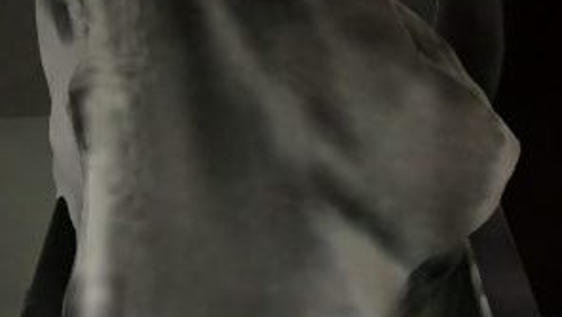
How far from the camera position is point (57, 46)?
13.0cm

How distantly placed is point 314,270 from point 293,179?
0.012m

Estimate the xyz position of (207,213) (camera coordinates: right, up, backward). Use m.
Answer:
(-0.009, -0.006, -0.111)

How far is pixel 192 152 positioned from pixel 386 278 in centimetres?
2.9

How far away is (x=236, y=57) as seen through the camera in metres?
0.118

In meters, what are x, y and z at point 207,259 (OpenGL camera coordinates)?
(-0.009, -0.012, -0.110)

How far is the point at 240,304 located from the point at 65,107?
0.108ft

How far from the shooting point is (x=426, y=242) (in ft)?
0.403

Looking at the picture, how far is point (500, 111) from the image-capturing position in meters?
0.251

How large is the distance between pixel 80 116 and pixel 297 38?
0.030m

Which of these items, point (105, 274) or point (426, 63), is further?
point (426, 63)

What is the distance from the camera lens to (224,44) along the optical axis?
0.119 metres

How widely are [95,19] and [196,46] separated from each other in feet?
0.045

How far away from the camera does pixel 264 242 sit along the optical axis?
0.113 metres

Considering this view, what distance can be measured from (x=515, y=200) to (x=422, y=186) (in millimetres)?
146

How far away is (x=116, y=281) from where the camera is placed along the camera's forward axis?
0.107 m

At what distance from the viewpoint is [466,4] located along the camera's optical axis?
0.273m

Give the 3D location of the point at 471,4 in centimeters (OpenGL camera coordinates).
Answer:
(5.4, 4.3, -26.9)

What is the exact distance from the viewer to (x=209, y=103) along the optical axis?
116 mm
